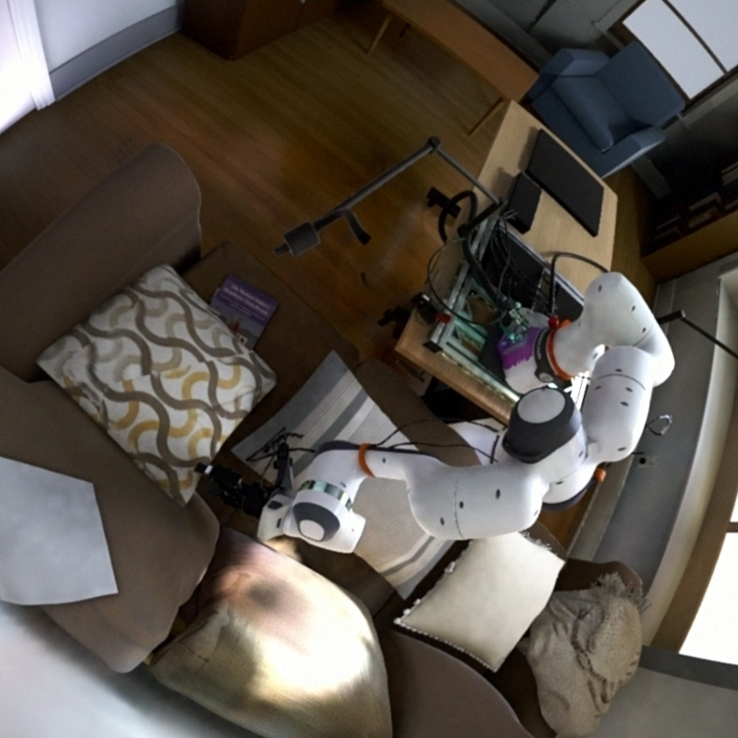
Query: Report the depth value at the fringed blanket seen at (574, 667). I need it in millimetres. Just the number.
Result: 1066
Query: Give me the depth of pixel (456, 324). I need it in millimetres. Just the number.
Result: 1009
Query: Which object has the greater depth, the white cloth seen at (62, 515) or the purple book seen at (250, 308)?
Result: purple book
